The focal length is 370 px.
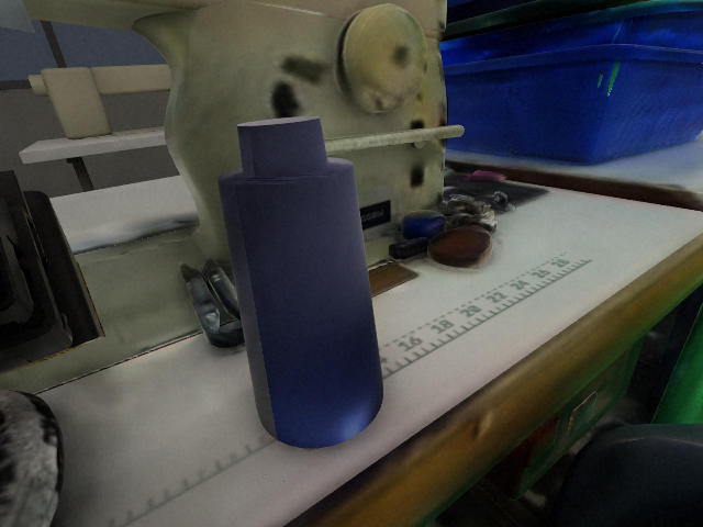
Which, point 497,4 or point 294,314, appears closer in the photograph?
point 294,314

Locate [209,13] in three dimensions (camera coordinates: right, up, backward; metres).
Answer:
(-0.075, 0.132, -0.194)

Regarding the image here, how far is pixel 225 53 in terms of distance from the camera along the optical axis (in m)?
0.203

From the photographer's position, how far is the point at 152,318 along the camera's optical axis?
20.0cm

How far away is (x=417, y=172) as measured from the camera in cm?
28.5

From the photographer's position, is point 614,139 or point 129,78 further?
point 129,78

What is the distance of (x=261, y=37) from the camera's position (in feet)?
0.664

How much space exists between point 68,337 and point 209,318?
78mm

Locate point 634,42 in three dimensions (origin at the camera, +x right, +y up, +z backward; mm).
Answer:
(250, 195, -323)

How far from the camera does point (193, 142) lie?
0.222 metres

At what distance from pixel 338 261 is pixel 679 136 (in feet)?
1.823

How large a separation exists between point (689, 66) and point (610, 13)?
154 mm

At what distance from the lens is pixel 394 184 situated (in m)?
0.277

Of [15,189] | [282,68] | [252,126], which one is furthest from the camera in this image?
[282,68]

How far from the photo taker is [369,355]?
11.9 centimetres

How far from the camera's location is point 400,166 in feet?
0.896

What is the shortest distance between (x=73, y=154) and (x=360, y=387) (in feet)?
5.083
